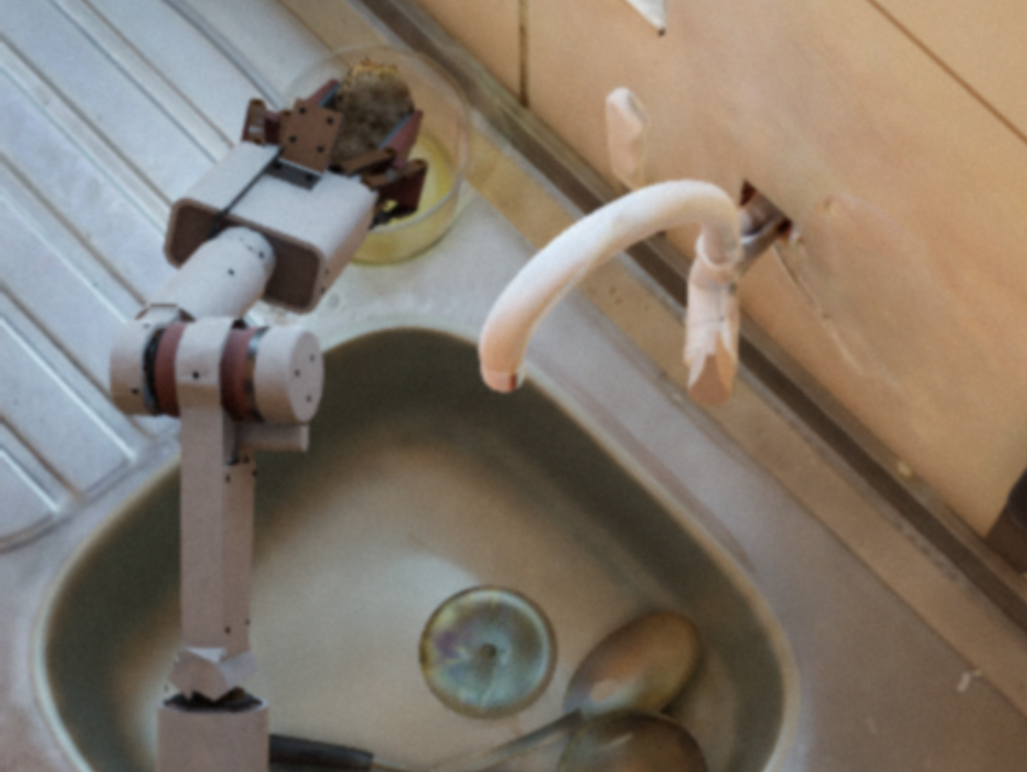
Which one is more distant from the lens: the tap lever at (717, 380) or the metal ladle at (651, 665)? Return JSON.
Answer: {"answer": "metal ladle"}
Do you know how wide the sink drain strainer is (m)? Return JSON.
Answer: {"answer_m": 0.09}
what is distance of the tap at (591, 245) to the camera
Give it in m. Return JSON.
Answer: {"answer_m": 1.29}
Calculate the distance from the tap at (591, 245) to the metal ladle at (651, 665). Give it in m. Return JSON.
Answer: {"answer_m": 0.51}
